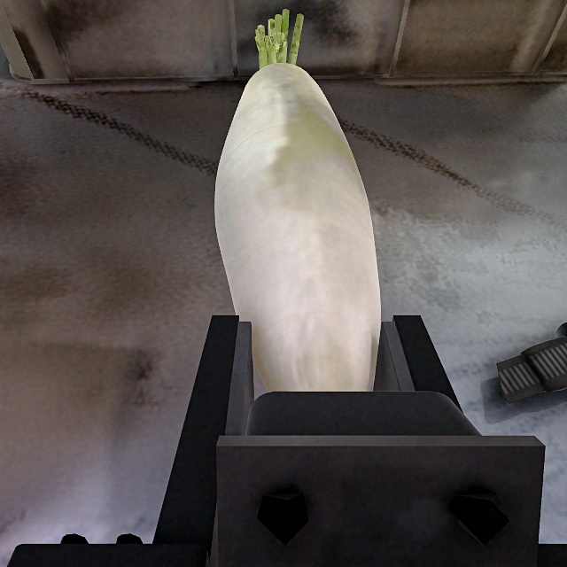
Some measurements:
Query: From this vantage point, how far off is the white radish at pixel column 288, row 236 in inches? No need to be exact. Leave out the unit.
Result: 5
Query: Which one is more in the foreground, the spot at pixel column 335, row 132 or the spot at pixel column 283, row 309?
Result: spot at pixel column 283, row 309
Query: How much more distant from the viewpoint is the spot at pixel column 217, row 355 than the spot at pixel column 438, row 504 in inches? No need to be exact. Leave out the unit.
Result: 3
Query: Has the spot at pixel column 82, row 547 got more than 1.6 inches of space between it and the camera? (yes/no)
Result: yes
Query: Need to know the nearer one: the spot at pixel column 269, row 322 or the spot at pixel column 321, row 111.
Result: spot at pixel column 269, row 322
Query: What is the distance between the white radish at pixel column 288, row 236 and the spot at pixel column 283, row 309, measured point to point in inches? No need to be exact. Leave out the unit.
Result: 1
